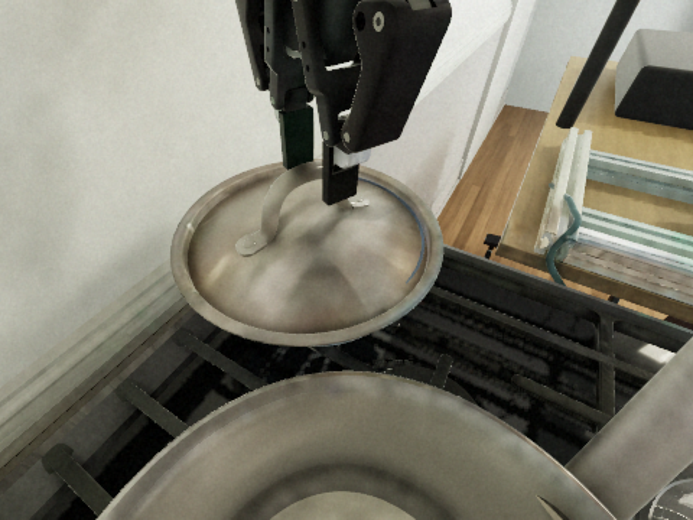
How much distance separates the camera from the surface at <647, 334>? 0.292 meters
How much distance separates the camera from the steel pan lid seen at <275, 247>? 0.220 meters
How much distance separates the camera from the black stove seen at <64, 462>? 0.192 meters
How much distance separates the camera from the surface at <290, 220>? 0.236 meters
